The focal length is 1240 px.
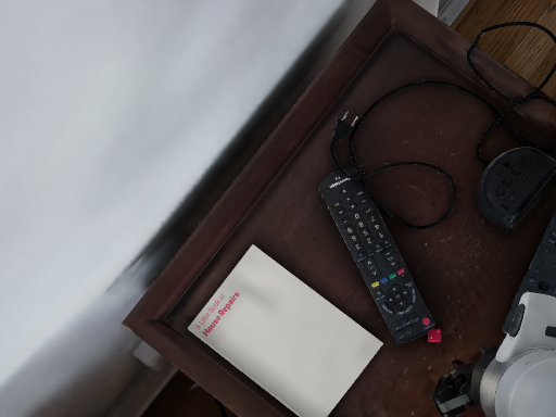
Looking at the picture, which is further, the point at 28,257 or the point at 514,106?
the point at 514,106

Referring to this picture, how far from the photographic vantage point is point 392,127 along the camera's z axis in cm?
145.2

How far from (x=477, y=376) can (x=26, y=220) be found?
0.430m

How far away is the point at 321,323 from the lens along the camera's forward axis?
140.5cm

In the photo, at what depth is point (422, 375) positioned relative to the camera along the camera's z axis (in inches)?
54.88

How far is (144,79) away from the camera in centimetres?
109.0

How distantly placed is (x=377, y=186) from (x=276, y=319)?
19.5cm

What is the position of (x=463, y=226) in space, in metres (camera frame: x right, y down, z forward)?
(0.213, 0.021, 1.423)

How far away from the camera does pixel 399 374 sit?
1.396 meters

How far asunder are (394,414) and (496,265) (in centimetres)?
20.5

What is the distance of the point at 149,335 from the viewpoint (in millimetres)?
1398

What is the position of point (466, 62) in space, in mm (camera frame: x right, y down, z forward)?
(220, -170, 1441)

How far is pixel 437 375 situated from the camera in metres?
1.393

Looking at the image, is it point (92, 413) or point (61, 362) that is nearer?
point (61, 362)

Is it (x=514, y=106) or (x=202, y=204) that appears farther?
(x=202, y=204)

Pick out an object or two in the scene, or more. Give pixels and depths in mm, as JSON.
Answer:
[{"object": "white booklet", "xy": [248, 335], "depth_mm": 1408}, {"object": "black clock", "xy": [522, 191], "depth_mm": 1383}, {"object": "black tv remote", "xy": [355, 204], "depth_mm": 1409}]

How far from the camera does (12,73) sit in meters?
0.862

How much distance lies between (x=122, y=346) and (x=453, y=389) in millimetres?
623
